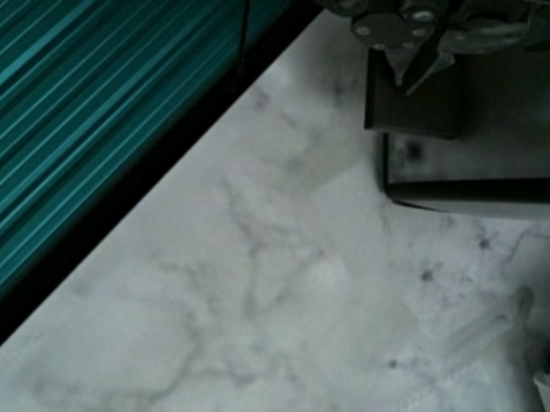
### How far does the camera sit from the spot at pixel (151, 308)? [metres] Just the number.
0.245

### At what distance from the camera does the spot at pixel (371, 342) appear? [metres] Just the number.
0.281

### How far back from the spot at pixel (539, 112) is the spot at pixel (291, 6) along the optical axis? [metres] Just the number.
0.164

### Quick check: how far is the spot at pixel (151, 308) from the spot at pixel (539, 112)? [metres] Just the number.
0.220

